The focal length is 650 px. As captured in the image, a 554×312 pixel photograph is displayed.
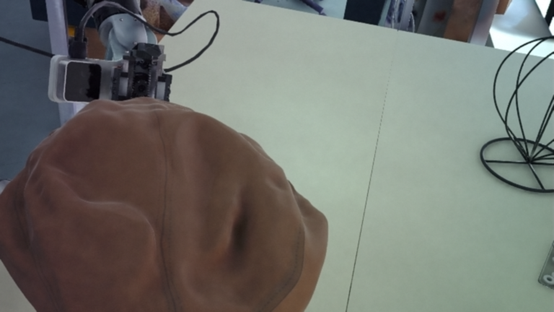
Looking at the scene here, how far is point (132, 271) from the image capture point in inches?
13.75

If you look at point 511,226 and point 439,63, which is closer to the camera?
point 511,226

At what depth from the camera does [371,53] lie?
46.13 inches

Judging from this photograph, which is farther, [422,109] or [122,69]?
[422,109]

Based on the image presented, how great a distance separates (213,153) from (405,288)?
0.36 meters

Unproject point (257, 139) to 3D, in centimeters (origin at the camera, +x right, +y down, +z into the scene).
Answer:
(-2.8, -2.3, 92.1)

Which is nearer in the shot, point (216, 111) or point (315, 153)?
point (315, 153)

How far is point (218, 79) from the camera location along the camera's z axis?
104.5cm

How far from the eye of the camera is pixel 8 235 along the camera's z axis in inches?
15.53

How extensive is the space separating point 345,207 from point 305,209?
36.3cm

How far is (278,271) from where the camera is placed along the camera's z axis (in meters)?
0.39

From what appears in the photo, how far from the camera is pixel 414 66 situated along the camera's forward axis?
3.764 feet

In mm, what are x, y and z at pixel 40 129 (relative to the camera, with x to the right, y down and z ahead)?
(-801, -89, 2195)

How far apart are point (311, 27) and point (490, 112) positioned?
14.91 inches

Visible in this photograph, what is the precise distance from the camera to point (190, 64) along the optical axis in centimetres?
107.5

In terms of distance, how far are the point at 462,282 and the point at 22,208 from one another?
1.647ft

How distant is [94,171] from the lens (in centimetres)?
41.9
